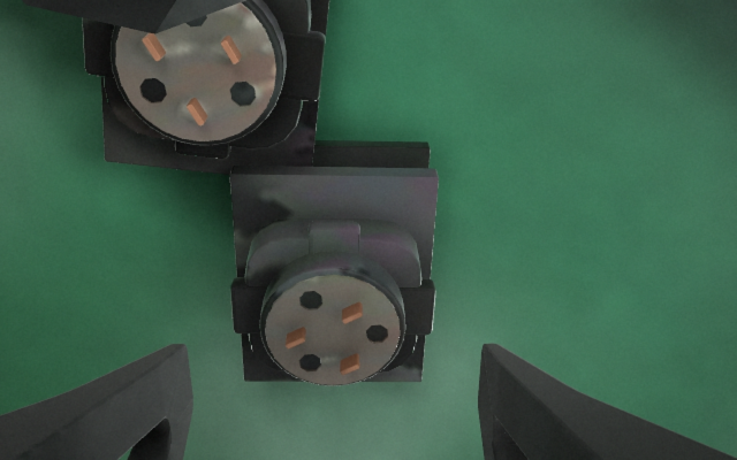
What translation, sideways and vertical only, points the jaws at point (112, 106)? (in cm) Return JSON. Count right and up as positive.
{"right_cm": -3.9, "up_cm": 4.7}
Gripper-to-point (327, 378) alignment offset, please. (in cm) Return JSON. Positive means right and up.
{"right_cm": -0.2, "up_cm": -0.6}
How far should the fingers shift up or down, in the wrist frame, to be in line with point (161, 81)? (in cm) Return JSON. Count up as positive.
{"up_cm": 5.3}
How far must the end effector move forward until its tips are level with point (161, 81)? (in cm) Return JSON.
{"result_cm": 0.7}
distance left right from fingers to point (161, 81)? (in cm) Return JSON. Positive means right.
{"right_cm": -2.8}
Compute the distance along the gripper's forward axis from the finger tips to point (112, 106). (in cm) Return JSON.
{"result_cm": 1.4}
